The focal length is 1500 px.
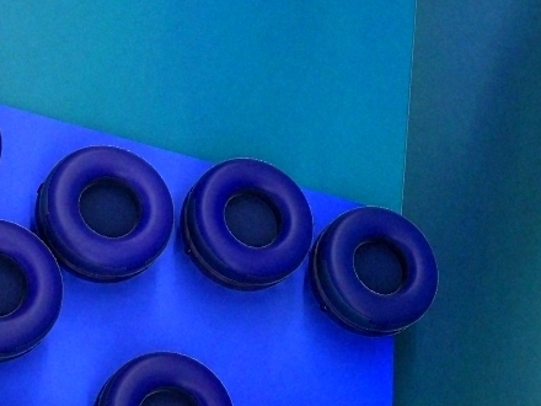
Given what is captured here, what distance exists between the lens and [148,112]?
0.959m

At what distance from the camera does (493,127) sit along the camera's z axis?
1.070m

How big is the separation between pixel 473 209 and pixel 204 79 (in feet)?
0.683

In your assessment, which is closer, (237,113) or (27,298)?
(27,298)

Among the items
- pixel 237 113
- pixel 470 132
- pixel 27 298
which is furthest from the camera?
pixel 470 132

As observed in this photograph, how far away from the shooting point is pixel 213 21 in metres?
1.005

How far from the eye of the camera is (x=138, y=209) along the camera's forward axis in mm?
883

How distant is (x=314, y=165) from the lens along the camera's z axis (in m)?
0.992

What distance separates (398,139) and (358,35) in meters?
0.081

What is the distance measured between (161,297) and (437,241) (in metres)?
0.209

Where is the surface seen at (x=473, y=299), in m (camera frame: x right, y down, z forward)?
(0.136, 0.065, 1.008)

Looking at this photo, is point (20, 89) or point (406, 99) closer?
point (20, 89)

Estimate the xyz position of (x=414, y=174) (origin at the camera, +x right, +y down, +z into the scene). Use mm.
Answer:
(98, -20, 1028)

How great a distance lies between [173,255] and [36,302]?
0.393ft

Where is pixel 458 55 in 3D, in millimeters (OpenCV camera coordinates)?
(134, -105, 1082)

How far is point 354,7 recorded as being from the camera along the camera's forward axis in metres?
1.055

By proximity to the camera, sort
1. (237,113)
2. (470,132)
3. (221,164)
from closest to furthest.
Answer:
1. (221,164)
2. (237,113)
3. (470,132)

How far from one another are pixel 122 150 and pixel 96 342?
11.4 cm

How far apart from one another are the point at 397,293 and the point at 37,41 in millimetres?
276

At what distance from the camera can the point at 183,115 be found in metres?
0.968

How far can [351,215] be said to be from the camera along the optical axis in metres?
0.930

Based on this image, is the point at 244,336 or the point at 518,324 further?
the point at 518,324

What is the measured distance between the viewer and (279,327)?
93.1 cm
